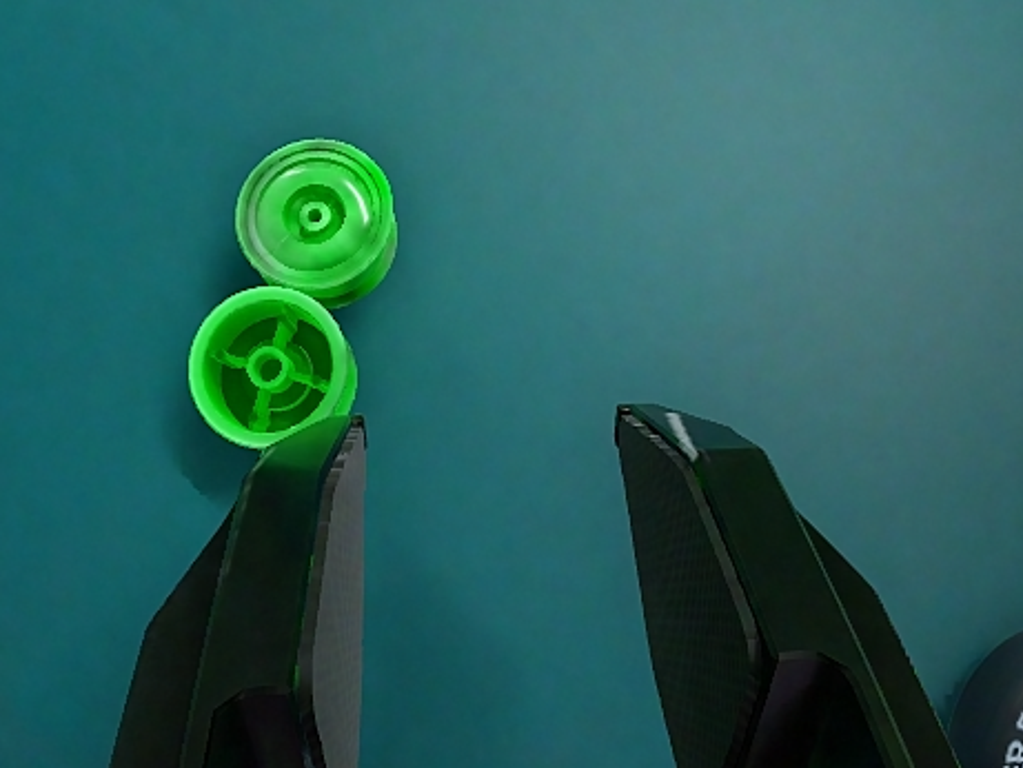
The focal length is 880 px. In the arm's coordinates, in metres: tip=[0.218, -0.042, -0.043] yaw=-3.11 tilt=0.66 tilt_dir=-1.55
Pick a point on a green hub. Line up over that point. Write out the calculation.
Green hub: pixel (298, 374)
Where the gripper would land: (480, 451)
Gap right in the picture ≈ -0.030 m
Gap up in the picture ≈ 0.012 m
Picture right, in the arm's axes = (cos(yaw), sin(yaw)) = (cos(-3.11), sin(-3.11)) = (-1.000, -0.032)
Picture up, in the arm's axes = (-sin(yaw), cos(yaw)) = (0.032, -1.000)
Move = gap right × picture right + gap up × picture up = -0.030 × (-1.000, -0.032) + 0.012 × (0.032, -1.000) = (0.030, -0.011) m
Goal = tip + move = (0.218, -0.042) + (0.030, -0.011) = (0.248, -0.053) m
Distance to move = √(0.030² + (-0.011)²) = 0.032 m
Lined up before moving (within 0.02 m)? 0.032 ≥ 0.02, so no
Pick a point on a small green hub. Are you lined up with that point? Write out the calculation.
Small green hub: pixel (325, 189)
Where the gripper would land: (480, 451)
Gap right in the picture ≈ -0.027 m
Gap up in the picture ≈ 0.043 m
Picture right, in the arm's axes = (cos(yaw), sin(yaw)) = (cos(-3.11), sin(-3.11)) = (-1.000, -0.032)
Picture up, in the arm's axes = (-sin(yaw), cos(yaw)) = (0.032, -1.000)
Move = gap right × picture right + gap up × picture up = -0.027 × (-1.000, -0.032) + 0.043 × (0.032, -1.000) = (0.028, -0.042) m
Goal = tip + move = (0.218, -0.042) + (0.028, -0.042) = (0.246, -0.084) m
Distance to move = √(0.028² + (-0.042)²) = 0.050 m
Lined up (within 0.02 m)? 0.050 ≥ 0.02, so no
